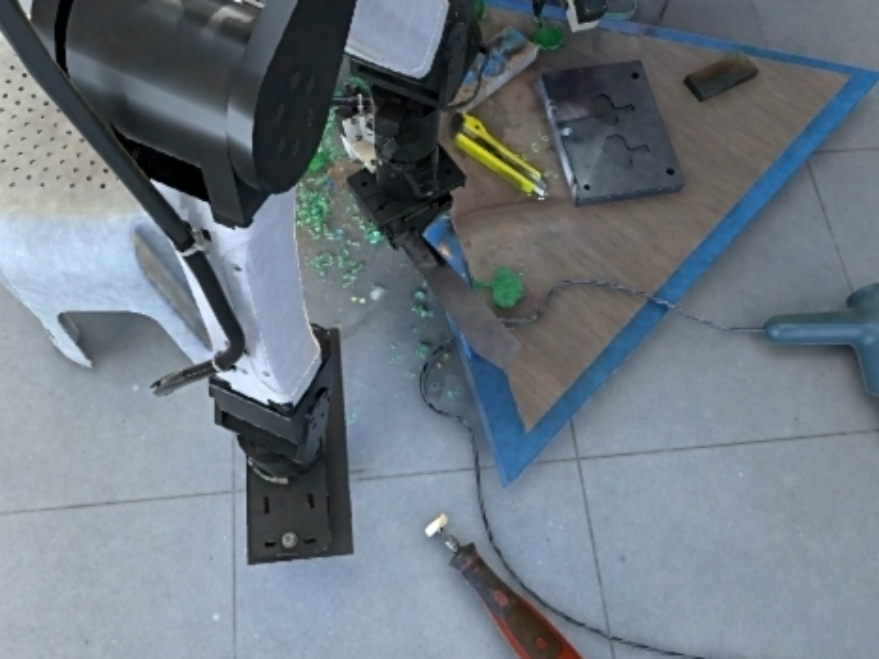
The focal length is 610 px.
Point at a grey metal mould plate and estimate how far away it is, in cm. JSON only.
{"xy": [614, 140], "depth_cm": 78.4}
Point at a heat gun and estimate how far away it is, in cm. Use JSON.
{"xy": [868, 328], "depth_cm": 72.6}
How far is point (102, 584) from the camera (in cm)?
65.8
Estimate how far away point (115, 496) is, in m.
0.687
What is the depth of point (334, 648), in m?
0.646
